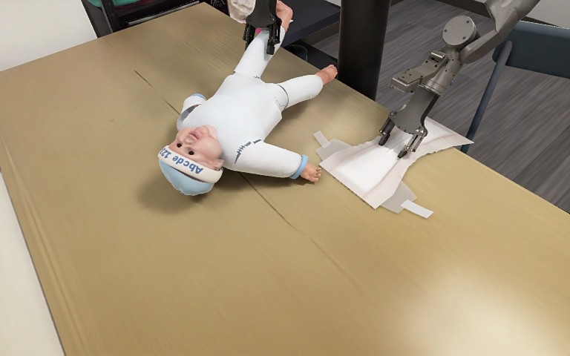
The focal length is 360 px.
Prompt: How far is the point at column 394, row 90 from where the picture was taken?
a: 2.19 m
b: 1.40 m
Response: a

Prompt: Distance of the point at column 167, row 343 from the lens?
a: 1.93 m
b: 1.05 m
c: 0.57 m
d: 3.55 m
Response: c

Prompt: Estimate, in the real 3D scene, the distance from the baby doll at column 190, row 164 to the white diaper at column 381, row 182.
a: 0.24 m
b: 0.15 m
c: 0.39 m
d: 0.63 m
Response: c

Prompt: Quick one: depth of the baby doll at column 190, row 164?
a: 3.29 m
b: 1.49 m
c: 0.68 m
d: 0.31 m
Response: c

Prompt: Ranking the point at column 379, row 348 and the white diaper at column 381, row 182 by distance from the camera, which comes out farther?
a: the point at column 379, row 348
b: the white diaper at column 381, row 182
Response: b

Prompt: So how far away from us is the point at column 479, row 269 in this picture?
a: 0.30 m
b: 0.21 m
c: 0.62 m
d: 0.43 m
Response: c

